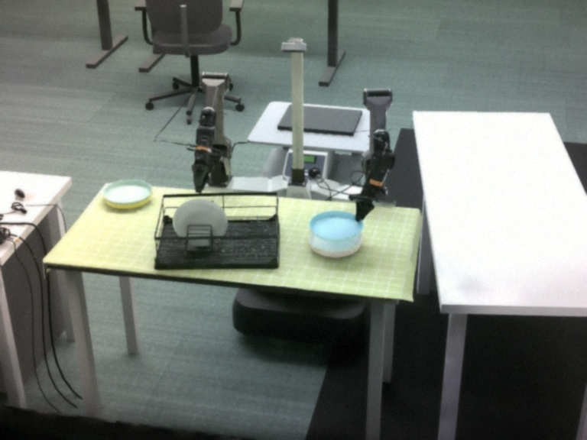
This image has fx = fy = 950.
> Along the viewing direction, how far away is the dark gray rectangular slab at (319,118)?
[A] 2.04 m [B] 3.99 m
[B] 3.99 m
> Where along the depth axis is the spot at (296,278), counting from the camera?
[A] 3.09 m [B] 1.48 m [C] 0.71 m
[A] 3.09 m
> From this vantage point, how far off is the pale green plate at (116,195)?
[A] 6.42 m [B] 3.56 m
[B] 3.56 m
